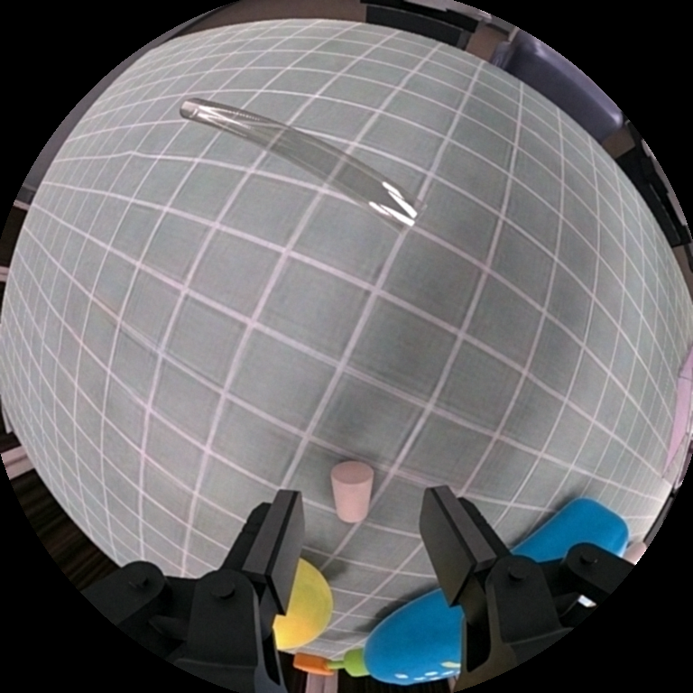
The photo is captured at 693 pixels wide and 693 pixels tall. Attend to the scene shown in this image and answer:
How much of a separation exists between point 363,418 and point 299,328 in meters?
0.051

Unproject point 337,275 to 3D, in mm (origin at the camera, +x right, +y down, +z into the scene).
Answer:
(-4, -33, 112)

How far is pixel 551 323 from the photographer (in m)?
0.113

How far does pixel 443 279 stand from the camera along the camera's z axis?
0.368 ft

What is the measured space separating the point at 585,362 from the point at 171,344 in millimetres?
256

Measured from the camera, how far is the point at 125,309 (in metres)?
0.113

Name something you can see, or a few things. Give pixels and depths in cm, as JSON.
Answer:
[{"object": "clear test tube", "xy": [274, 133], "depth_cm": 9.1}, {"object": "pale pink plug", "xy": [349, 485], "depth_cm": 9.5}]

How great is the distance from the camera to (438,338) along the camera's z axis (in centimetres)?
11.3

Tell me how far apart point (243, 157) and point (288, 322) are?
107mm

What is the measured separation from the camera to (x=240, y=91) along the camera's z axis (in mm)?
107

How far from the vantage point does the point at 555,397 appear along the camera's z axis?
0.374 ft

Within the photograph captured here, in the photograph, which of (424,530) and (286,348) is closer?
(424,530)

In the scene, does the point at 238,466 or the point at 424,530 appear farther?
the point at 238,466

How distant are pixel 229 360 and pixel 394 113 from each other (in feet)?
0.588

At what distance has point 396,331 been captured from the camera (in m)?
0.113

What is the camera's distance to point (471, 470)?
115 millimetres

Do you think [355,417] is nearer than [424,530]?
No

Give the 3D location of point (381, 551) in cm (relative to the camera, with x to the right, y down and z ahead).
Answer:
(2.2, 12.8, 11.8)
